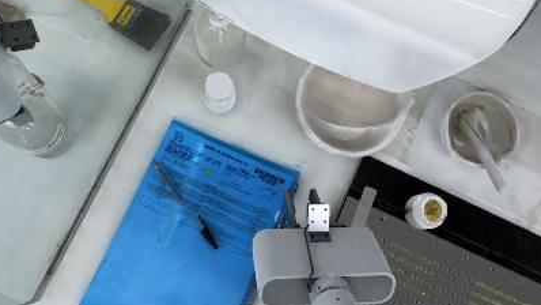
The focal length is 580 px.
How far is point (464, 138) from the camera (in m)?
0.968
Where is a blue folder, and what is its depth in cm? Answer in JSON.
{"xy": [174, 282], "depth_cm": 87.2}
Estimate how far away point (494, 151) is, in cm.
95.0
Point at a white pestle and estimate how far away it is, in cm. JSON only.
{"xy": [472, 131], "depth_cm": 93.2}
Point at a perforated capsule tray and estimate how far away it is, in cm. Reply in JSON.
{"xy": [450, 287], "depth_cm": 86.5}
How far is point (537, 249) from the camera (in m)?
0.928
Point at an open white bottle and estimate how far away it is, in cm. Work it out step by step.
Position in the image: (413, 217)
Edge pixels: (405, 211), (447, 211)
Size in the image = 447 - 405 = 42 px
Actual size ~ 6.6 cm
Depth = focal length * actual size / size in the image = 580 * 6.6 / 42 = 91.1 cm
